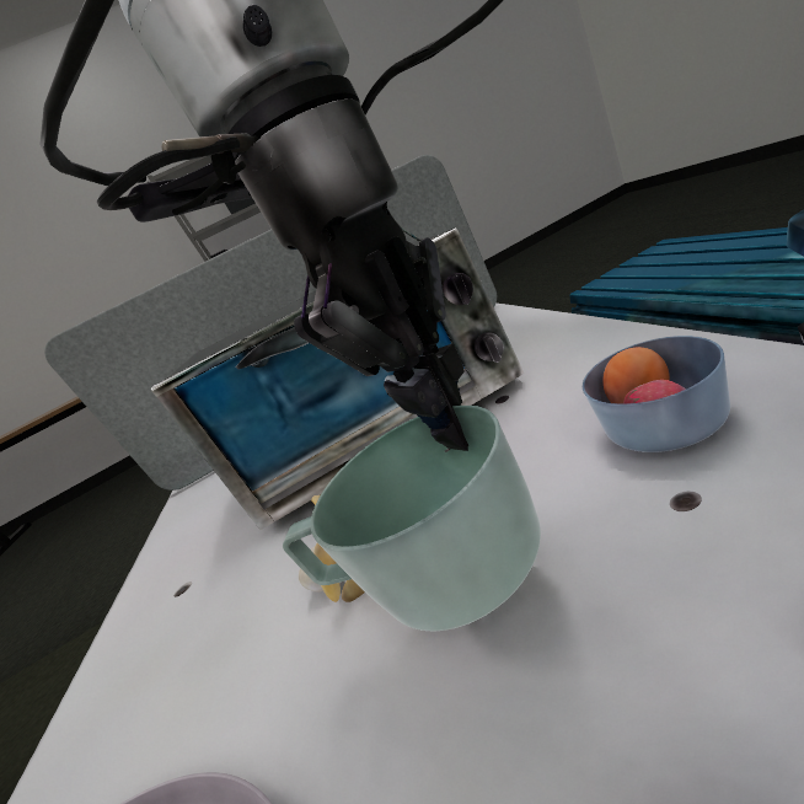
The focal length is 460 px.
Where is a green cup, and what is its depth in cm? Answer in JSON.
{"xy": [460, 543], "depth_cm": 23.2}
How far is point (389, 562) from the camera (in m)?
0.230
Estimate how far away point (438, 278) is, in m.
0.321
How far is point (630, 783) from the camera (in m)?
0.204
